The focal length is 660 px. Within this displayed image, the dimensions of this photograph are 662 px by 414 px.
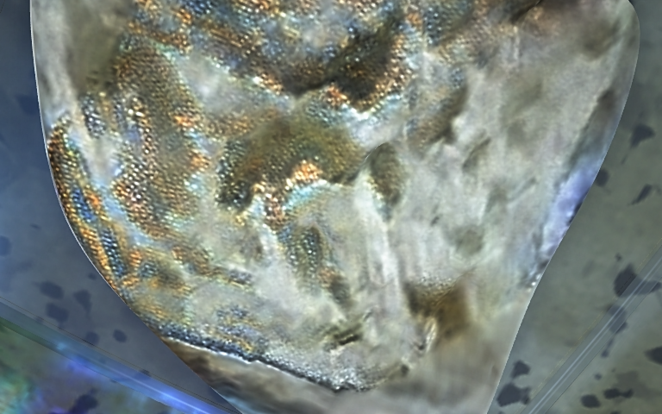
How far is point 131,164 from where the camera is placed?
3.91 inches

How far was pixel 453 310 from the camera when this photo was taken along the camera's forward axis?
111 mm

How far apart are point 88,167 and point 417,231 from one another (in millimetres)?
51

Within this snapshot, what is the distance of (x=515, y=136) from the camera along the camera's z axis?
0.100 meters

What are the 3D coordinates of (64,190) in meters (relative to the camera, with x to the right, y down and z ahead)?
(-0.040, -0.003, 0.100)

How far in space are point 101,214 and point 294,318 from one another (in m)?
0.035

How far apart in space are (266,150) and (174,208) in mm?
17

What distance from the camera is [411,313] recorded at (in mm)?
109

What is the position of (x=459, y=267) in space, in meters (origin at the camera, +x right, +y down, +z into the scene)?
(0.021, 0.010, 0.106)

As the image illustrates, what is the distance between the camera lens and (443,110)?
0.318ft

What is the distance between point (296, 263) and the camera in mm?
106

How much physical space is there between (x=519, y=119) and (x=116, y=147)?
0.060m

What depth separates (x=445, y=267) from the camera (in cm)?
10.6

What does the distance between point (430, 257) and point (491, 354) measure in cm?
2.1

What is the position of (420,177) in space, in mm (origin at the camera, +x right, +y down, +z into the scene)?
(14, -5, 101)

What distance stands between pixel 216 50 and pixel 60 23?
0.022m

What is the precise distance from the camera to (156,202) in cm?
10.0

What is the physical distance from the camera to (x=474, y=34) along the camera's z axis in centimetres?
9.3
